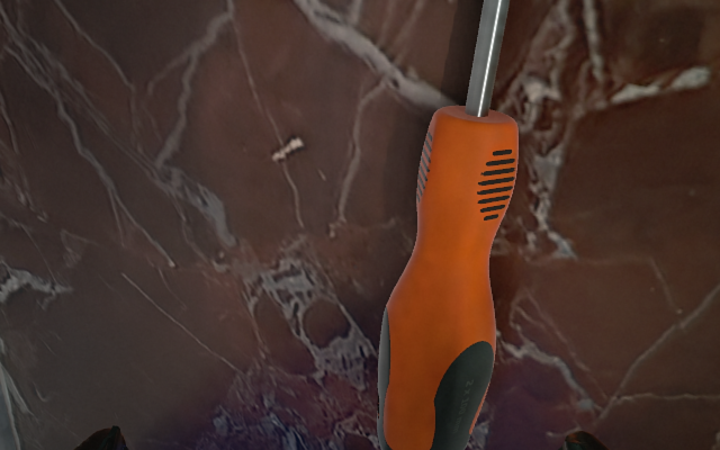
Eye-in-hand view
Input: Measure how far the orange screwdriver at <448, 351> and point <685, 327> are from each other. No need to be exact.
Output: Just about 2 inches.
Input: Measure how far point <332, 62> and point <117, 56> are from each other. No need to be exact.
Output: Just about 3 inches.
Input: Measure how far point <713, 57> and point <312, 55> are from each other. No need to be exact.
Output: Just about 4 inches.
